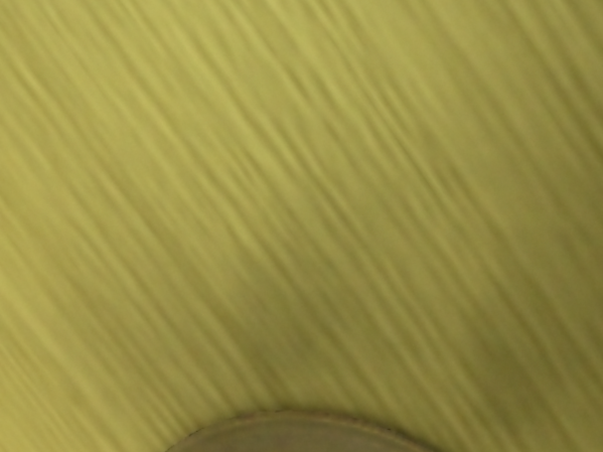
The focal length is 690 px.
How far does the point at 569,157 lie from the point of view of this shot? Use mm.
125mm
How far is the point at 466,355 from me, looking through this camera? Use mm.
141mm
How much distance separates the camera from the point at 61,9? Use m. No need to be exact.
0.13m
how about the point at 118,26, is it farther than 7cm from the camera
yes
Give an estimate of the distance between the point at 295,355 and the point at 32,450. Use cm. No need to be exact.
7cm
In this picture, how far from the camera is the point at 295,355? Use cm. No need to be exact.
15cm
